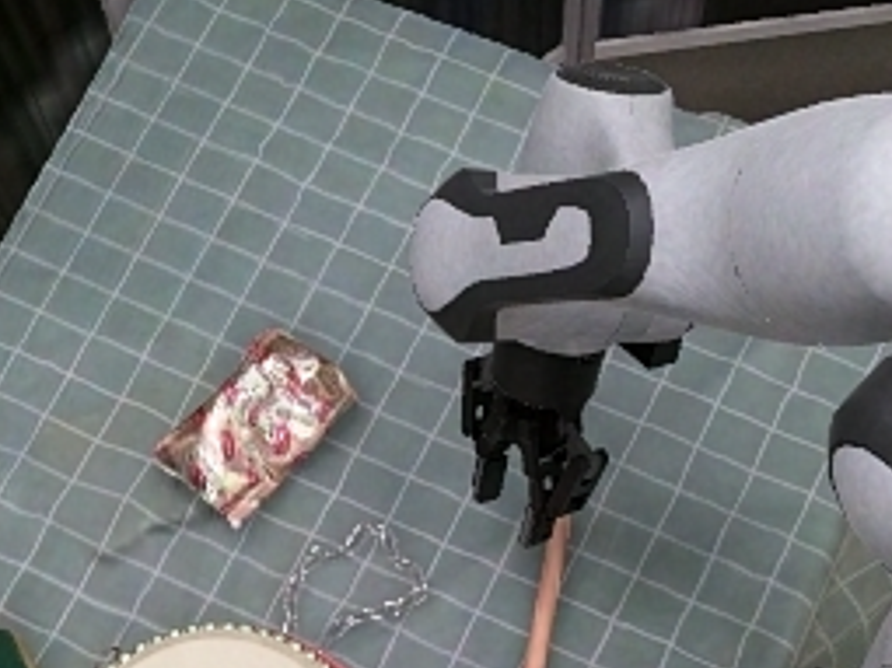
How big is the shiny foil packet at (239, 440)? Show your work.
Real span ≈ 14.4 cm
Opposite edges: (196, 489), (318, 353)
Span in pixels = sqrt((318 - 196)^2 + (489 - 353)^2) = 183 px
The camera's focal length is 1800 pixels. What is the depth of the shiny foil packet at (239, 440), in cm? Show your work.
Distance = focal length * real span / span in pixels = 1800 * 14.4 / 183 = 141.6 cm
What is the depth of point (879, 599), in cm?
146.9
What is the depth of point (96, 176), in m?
1.507
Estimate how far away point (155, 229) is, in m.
1.489
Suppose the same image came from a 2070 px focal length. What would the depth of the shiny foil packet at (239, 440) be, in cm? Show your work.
Distance = focal length * real span / span in pixels = 2070 * 14.4 / 183 = 162.9 cm
